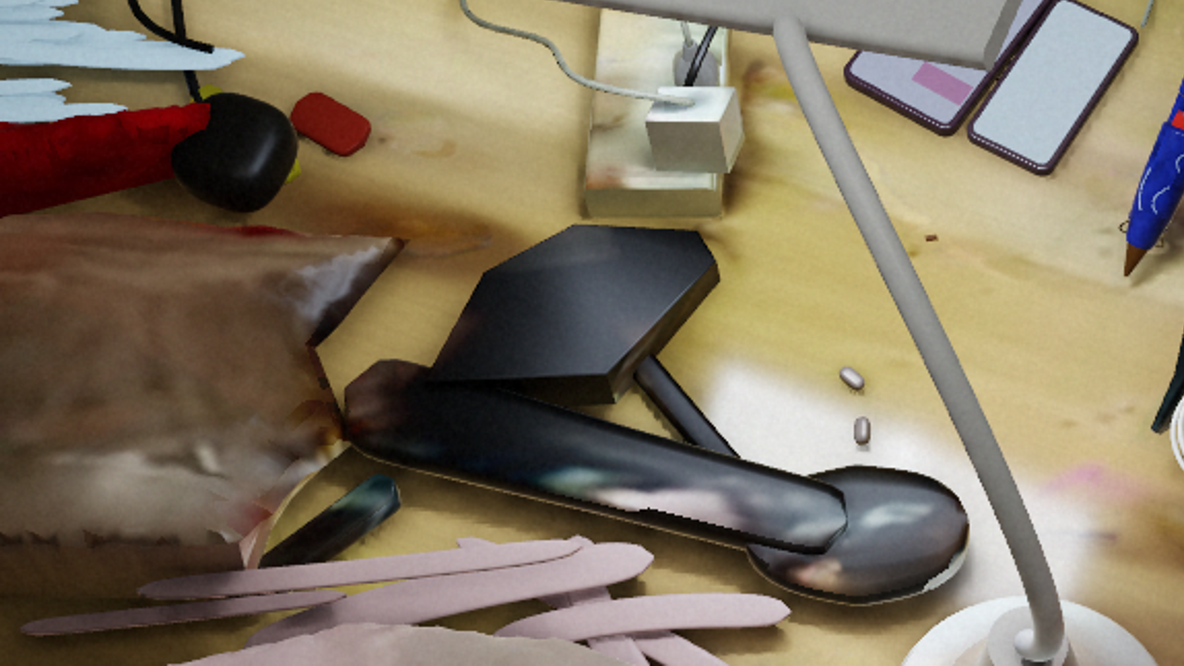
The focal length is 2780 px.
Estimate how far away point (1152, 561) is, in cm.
149.3
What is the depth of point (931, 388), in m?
1.56
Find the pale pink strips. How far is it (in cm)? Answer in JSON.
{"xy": [566, 568], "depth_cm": 151.1}
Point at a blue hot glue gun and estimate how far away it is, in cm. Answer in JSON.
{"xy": [1162, 170], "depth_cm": 153.8}
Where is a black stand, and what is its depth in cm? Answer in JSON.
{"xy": [582, 328], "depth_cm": 155.8}
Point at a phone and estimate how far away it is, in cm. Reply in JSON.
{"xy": [1011, 120], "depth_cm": 162.8}
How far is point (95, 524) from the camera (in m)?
1.46
